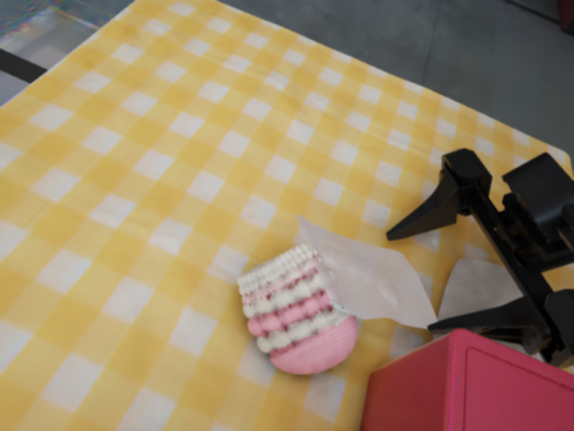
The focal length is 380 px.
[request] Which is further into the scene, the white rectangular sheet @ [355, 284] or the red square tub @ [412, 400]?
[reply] white rectangular sheet
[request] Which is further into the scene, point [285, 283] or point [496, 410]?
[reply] point [285, 283]
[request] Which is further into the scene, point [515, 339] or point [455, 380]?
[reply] point [515, 339]
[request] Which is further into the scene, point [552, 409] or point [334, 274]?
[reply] point [334, 274]
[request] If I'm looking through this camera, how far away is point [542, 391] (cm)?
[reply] 20.4
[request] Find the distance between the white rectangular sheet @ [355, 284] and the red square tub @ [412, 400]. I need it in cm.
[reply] 8.5
